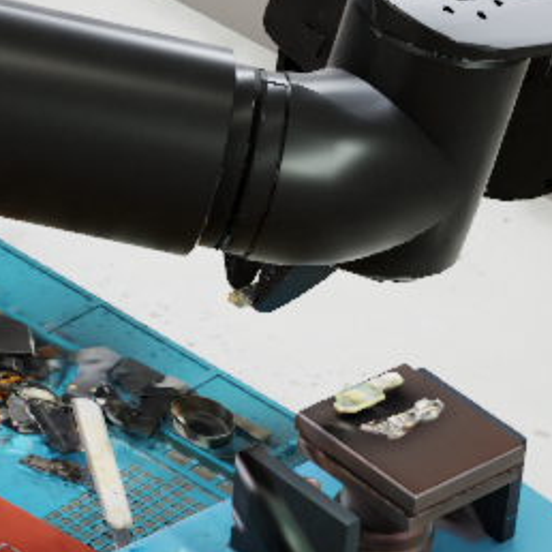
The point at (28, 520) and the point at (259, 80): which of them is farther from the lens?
the point at (28, 520)
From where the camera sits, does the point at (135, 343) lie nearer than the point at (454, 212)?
no
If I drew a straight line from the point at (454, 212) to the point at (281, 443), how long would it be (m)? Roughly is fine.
approx. 0.6 metres
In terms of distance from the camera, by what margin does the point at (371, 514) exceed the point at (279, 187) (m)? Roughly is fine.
approx. 0.4 metres
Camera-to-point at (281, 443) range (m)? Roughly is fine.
approx. 2.4 metres
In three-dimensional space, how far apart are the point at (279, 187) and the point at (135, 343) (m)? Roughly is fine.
approx. 0.8 metres
